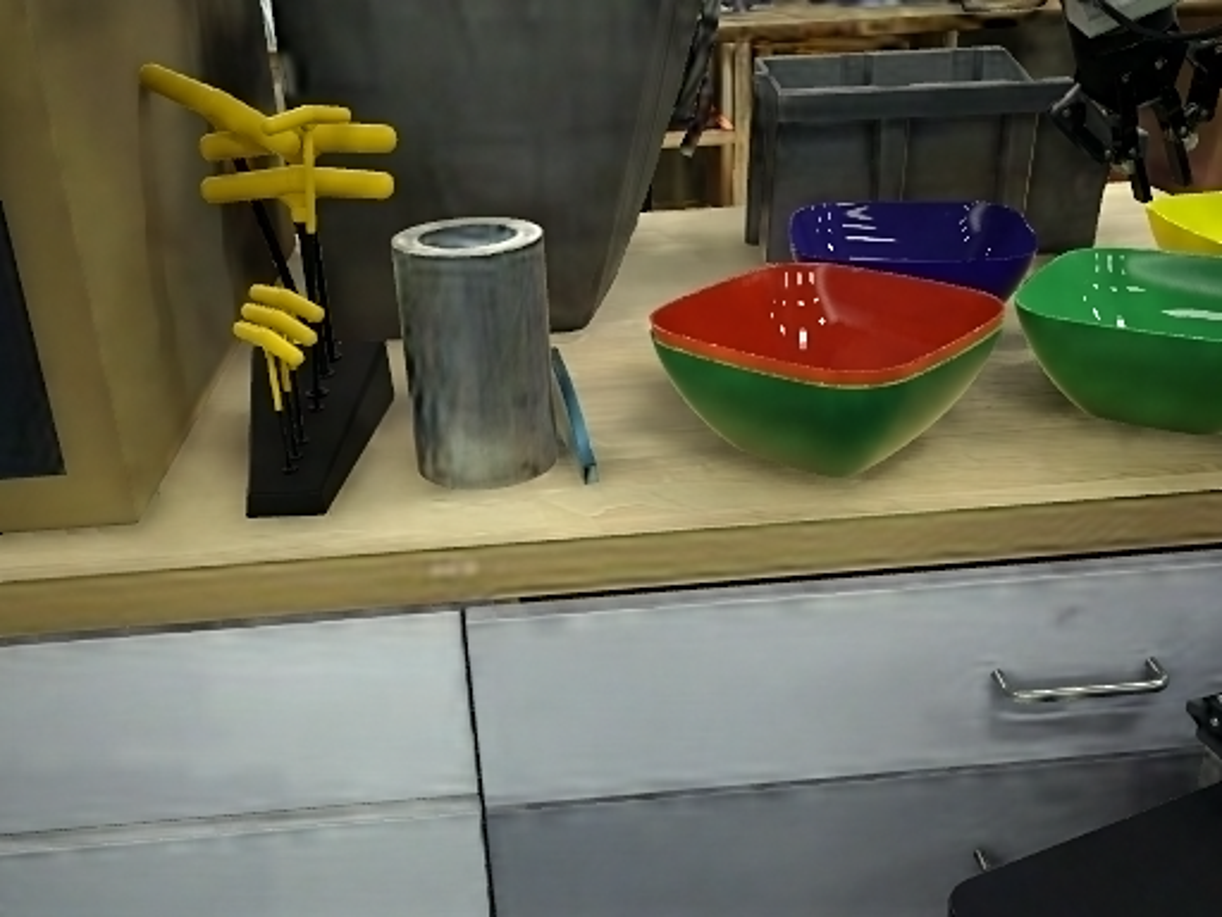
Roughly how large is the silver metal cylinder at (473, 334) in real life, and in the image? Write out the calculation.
True size ≈ 17.9 cm
Edges: (466, 217), (484, 489)
Size in the image = √((484 − 466)² + (489 − 217)²) = 273 px
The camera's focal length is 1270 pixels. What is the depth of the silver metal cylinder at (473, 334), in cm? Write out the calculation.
Distance = focal length × true size ÷ size in the image = 1270 × 17.9 ÷ 273 = 83.3 cm
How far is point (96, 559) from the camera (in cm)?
76.1
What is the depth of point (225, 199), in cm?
86.1
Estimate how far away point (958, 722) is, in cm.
83.1
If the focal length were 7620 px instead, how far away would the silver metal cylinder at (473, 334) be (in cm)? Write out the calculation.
Distance = focal length × true size ÷ size in the image = 7620 × 17.9 ÷ 273 = 499.6 cm
